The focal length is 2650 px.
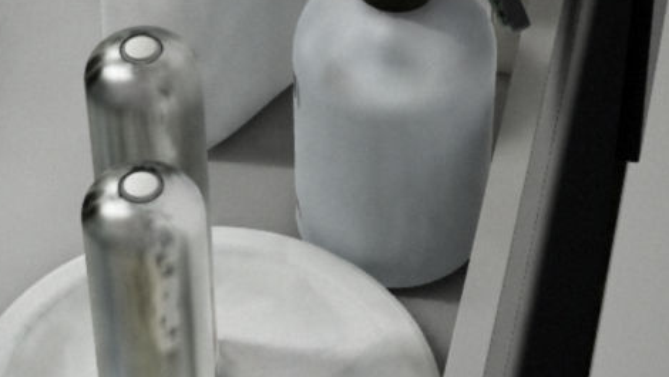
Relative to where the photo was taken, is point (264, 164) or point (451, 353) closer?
point (451, 353)

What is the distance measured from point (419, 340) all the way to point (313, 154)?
10.3 centimetres

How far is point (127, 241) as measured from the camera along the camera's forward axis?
106.4 centimetres

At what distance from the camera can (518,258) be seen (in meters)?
1.27

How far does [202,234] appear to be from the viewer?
1.08 metres

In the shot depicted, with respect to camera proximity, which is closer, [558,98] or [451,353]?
[451,353]

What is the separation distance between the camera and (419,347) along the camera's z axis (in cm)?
127.4

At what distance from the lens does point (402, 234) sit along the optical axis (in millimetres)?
1291

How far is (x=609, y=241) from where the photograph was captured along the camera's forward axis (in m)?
2.57

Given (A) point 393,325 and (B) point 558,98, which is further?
(B) point 558,98

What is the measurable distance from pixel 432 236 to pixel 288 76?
16.2 cm

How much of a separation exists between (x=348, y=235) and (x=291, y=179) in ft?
0.29

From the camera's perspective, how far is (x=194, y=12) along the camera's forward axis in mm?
1313

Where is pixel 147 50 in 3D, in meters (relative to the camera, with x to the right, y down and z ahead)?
(-0.080, -0.059, 1.124)

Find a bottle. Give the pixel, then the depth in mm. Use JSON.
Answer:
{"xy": [399, 101], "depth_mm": 1227}

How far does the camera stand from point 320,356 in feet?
4.25

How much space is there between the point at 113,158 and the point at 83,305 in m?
0.17

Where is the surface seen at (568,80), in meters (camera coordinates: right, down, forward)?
(0.129, -0.059, 1.457)
